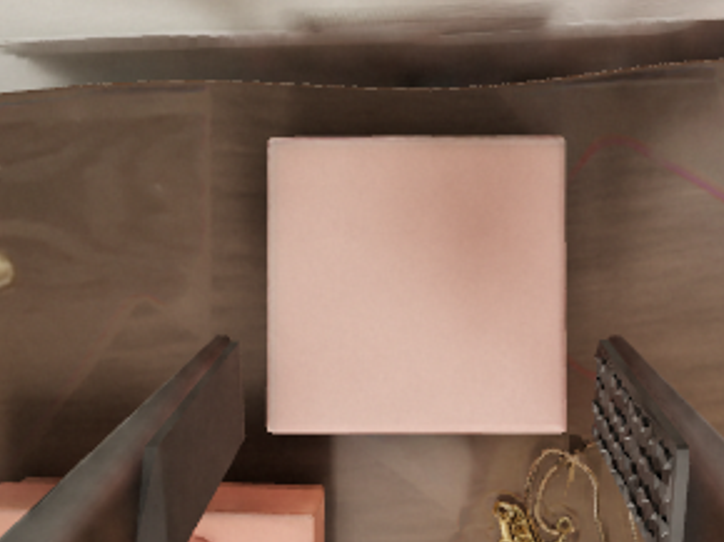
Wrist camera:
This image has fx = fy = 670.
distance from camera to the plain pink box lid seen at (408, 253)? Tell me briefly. Maybe 16.4 centimeters.
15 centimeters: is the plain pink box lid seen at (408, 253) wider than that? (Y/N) N
